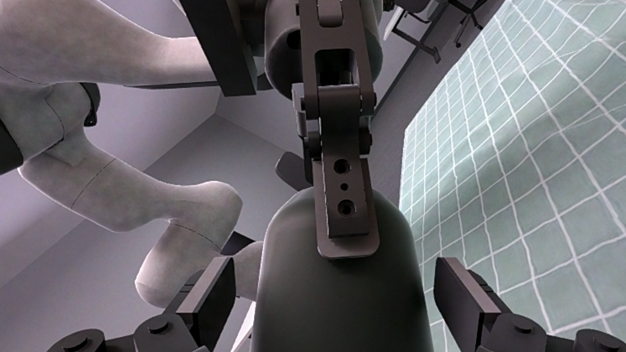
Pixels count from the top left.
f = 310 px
Q: Checking: how far is the spot at column 620, row 346 from my camera right now, in centimetres?
A: Maybe 7.7 cm.
Q: Estimate the distance from the camera to the spot at column 0, row 126. In centimetres, please.
A: That's 39.4 cm.
Q: Judging by depth only, is the spot at column 481, row 60 nearer to the viewer than the spot at column 343, row 17?
A: Nope
Q: By what amount is the spot at column 532, row 179 deeper than the spot at column 220, row 13, in centimetres?
A: The gap is 14.3 cm.
Q: Work out how far the spot at column 285, row 78 is from the camera's viewpoint. In centimetres, please.
A: Looks like 19.5 cm.
Q: How far is the spot at column 481, row 60 located from the spot at column 0, row 126, in centimetres?
A: About 75.6 cm, straight-line.
